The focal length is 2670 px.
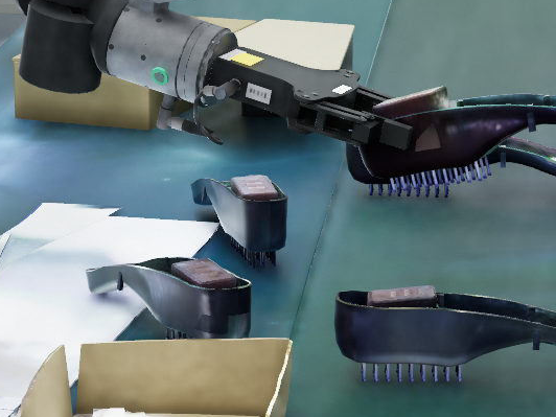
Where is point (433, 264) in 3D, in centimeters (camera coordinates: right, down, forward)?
(11.9, 4.3, 204.6)

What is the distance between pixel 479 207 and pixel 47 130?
46.4 cm

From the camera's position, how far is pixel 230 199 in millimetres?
2031

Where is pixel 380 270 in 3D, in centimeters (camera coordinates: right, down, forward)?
(7.8, 4.7, 203.3)

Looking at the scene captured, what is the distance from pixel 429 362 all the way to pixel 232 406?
0.508 ft

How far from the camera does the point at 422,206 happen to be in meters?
2.217

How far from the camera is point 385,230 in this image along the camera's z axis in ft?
7.034

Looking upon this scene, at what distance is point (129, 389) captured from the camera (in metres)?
1.677

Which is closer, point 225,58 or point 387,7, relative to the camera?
point 225,58

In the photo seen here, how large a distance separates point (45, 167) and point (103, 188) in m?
0.093

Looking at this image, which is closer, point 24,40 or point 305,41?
point 24,40

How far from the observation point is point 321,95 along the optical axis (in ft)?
5.923

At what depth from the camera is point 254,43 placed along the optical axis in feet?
8.373

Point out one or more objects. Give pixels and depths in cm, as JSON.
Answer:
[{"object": "long white strip", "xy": [2, 244], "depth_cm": 206.0}, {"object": "large white sheet", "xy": [54, 225], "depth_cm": 212.7}]

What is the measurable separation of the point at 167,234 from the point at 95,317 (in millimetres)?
225

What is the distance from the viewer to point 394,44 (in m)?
2.883

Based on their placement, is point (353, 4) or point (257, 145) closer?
point (257, 145)

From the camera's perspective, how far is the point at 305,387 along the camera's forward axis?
1.763 m
